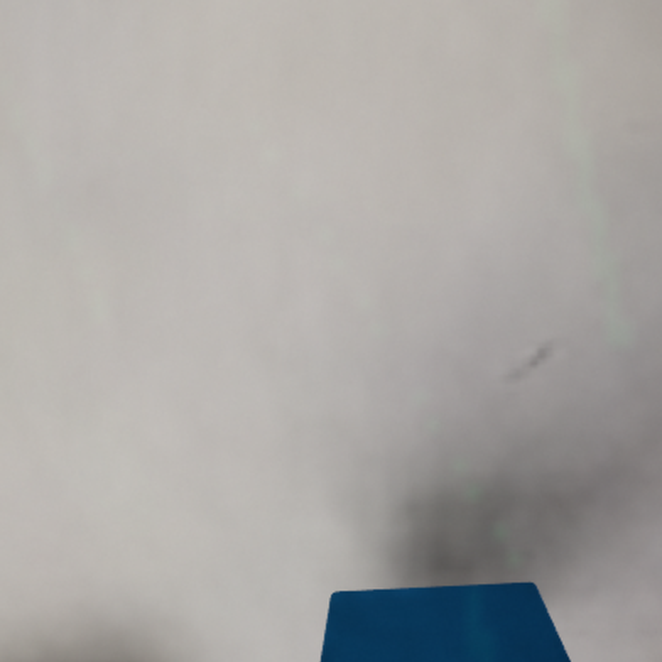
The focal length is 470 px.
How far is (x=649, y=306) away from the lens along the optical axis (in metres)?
0.120

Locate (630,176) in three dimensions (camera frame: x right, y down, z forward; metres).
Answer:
(0.082, -0.042, 0.116)

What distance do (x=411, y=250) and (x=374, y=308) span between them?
1.9 cm

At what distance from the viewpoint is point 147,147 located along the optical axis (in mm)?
133

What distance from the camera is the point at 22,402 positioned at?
0.496ft

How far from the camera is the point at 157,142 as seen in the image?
0.132 m

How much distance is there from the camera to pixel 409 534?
14.2 cm

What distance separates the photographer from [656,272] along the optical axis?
4.67 inches

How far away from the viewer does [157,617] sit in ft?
0.521

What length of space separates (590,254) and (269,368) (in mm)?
96

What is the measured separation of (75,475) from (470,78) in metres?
0.160

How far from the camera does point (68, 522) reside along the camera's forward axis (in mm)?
157

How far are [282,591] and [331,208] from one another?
0.119m

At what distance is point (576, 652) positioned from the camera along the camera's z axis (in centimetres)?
14.2

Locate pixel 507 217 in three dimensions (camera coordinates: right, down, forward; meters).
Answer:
(0.050, -0.031, 0.122)

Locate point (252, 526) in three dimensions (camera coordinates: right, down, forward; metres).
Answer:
(-0.021, 0.060, 0.149)
